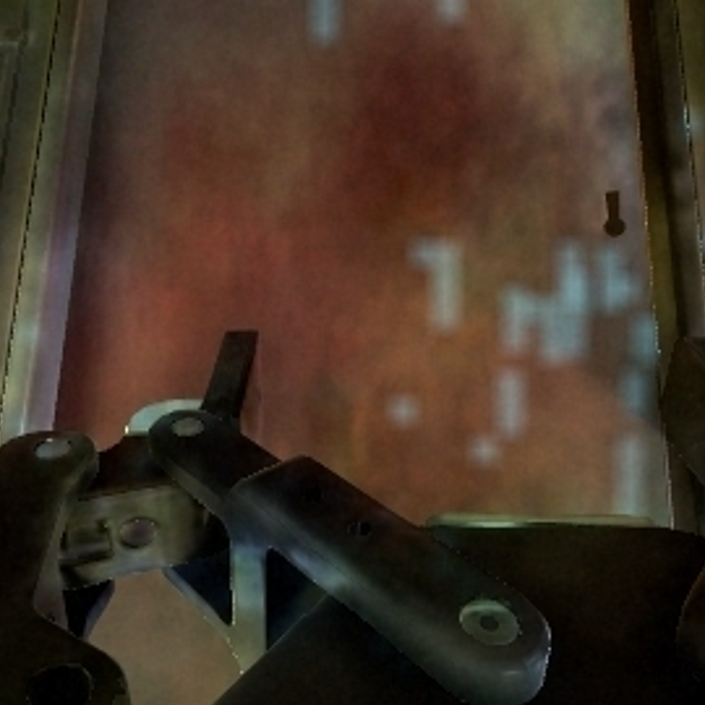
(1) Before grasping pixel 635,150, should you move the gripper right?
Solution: Yes.
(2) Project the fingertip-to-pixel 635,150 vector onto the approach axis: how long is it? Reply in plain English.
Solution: Approximately 2.5 centimeters.
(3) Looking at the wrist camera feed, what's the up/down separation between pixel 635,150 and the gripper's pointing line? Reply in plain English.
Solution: It's 4.1 centimeters up.
